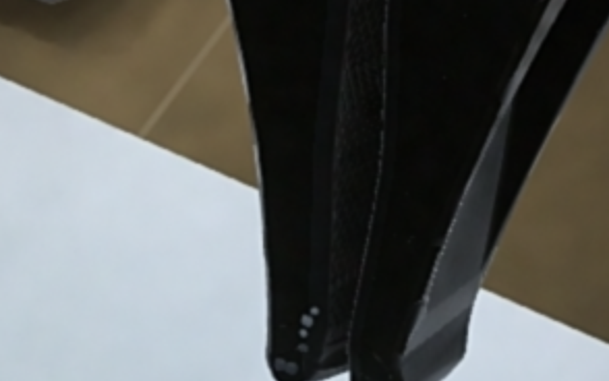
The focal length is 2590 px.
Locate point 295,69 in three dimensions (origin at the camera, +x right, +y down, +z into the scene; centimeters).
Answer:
(-0.1, -1.3, 26.8)

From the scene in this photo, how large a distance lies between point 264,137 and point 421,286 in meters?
0.023

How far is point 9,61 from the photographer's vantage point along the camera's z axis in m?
1.499

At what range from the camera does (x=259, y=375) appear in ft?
1.598

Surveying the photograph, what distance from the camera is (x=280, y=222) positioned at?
27.6cm

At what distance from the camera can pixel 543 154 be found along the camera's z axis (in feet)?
4.662

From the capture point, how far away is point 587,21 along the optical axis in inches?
11.29

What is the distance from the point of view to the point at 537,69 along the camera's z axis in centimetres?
29.0

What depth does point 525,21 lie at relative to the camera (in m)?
0.254

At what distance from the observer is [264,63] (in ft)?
0.885

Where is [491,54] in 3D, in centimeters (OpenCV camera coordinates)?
(1.9, -1.4, 25.8)

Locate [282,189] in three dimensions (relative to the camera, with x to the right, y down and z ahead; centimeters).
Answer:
(-0.2, 0.0, 27.5)

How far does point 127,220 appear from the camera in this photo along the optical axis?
511 millimetres

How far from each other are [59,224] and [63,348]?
0.029 m
